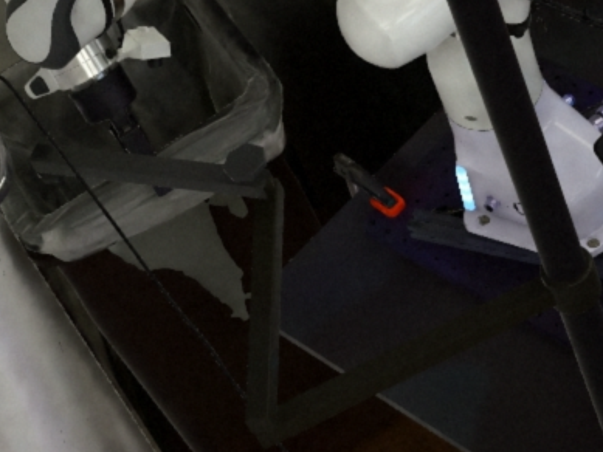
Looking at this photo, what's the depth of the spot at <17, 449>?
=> Around 2.14 m
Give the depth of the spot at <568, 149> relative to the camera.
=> Around 2.37 m
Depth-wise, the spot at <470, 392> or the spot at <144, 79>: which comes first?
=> The spot at <470, 392>
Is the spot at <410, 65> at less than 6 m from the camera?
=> Yes
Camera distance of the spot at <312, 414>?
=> Around 1.85 m
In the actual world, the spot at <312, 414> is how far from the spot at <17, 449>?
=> Around 0.41 m
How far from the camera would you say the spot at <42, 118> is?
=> Around 3.07 m
